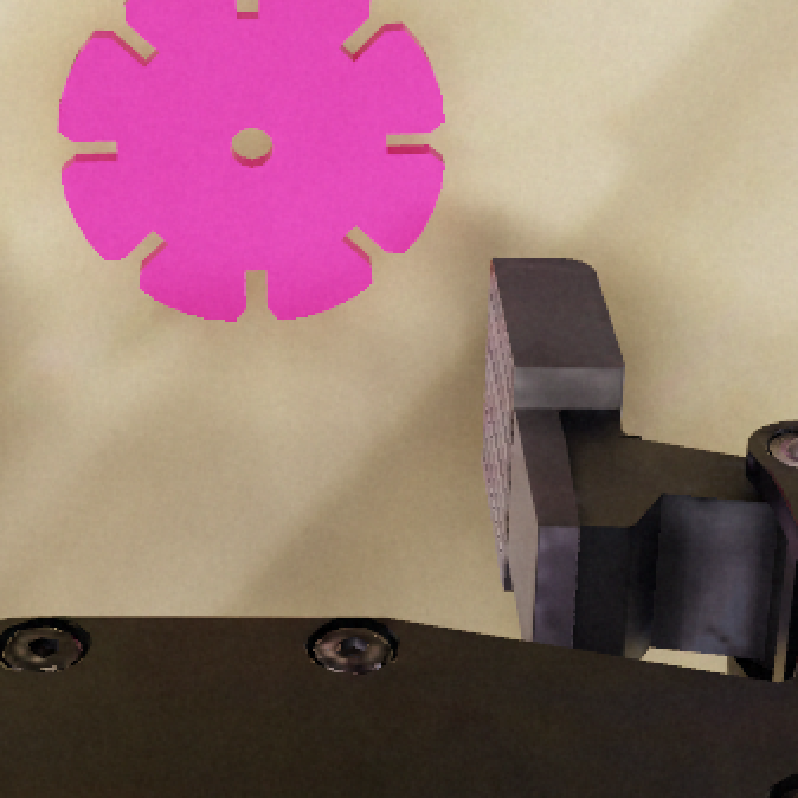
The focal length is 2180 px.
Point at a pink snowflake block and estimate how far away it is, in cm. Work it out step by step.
Pixel: (287, 91)
Endpoints: (68, 138), (385, 138)
Size in pixels = 385 - 68 = 317 px
Physical size ≈ 2.6 cm
Distance = focal length * physical size / size in pixels = 2180 * 2.6 / 317 = 17.9 cm
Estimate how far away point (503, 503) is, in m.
0.15
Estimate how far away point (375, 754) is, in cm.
10.5
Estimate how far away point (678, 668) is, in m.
0.11
